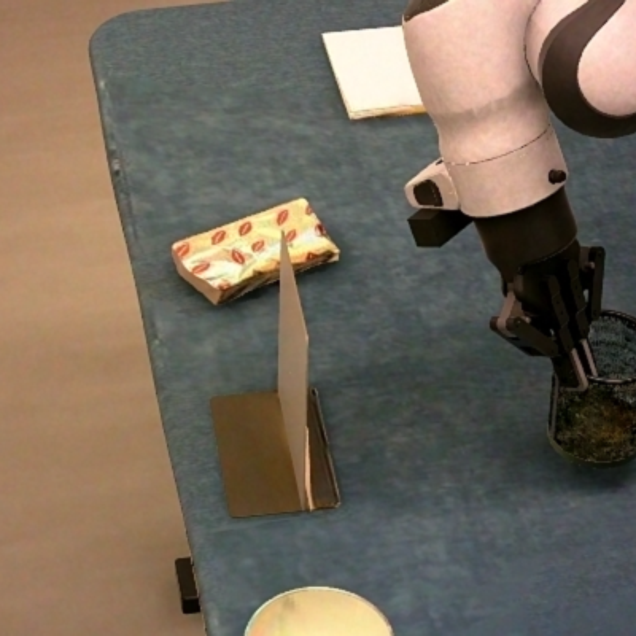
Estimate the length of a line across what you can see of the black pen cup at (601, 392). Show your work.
Actual span ≈ 13.1 cm
Edges: (588, 467), (616, 310)
Span in pixels = √((616 − 588)² + (467 − 310)²) = 159 px
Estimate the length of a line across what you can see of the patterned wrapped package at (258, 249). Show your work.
Actual span ≈ 14.2 cm
Edges: (184, 278), (322, 225)
Span in pixels = √((322 − 184)² + (278 − 225)²) = 148 px
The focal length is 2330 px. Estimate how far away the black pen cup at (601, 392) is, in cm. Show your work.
Distance from the camera = focal length × actual span / span in pixels = 2330 × 13.1 / 159 = 192.0 cm
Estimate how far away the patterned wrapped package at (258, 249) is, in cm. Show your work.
Distance from the camera = focal length × actual span / span in pixels = 2330 × 14.2 / 148 = 223.6 cm
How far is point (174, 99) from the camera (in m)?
2.364
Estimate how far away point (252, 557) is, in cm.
188.9
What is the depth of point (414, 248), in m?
2.188
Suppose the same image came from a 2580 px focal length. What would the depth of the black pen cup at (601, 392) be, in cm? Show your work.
Distance from the camera = focal length × actual span / span in pixels = 2580 × 13.1 / 159 = 212.6 cm
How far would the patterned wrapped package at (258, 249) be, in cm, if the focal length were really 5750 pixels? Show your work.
Distance from the camera = focal length × actual span / span in pixels = 5750 × 14.2 / 148 = 551.7 cm
